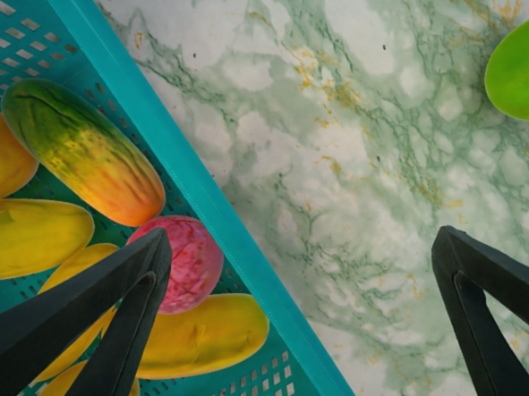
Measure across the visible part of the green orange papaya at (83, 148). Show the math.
Real size ≈ 4.9 cm
Edge pixels: (58, 178), (109, 120)
Apparent size = √((109 − 58)² + (178 − 120)²) = 77 px
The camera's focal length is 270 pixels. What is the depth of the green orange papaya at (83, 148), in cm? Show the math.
Distance = focal length × real size ÷ apparent size = 270 × 4.9 ÷ 77 = 17.2 cm
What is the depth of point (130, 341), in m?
0.073
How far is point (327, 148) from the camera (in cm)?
22.9
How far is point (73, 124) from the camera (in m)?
0.169
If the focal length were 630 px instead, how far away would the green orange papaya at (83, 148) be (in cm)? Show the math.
Distance = focal length × real size ÷ apparent size = 630 × 4.9 ÷ 77 = 40.1 cm
